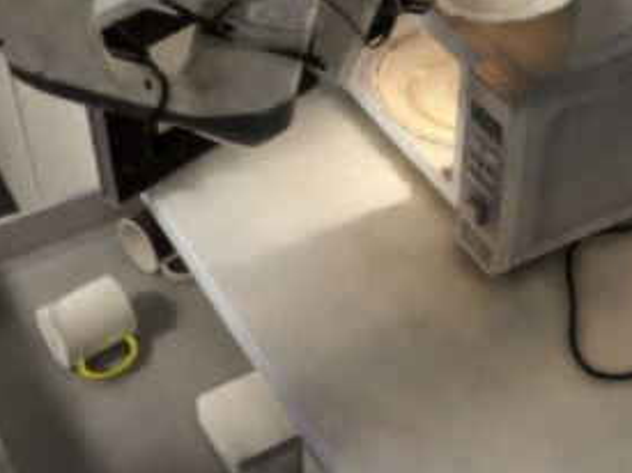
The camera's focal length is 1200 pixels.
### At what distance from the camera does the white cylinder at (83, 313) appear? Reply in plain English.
Estimated at 148 centimeters.

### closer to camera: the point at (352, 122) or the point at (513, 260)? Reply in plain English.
That's the point at (513, 260).

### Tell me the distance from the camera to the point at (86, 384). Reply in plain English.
I'd estimate 149 centimeters.

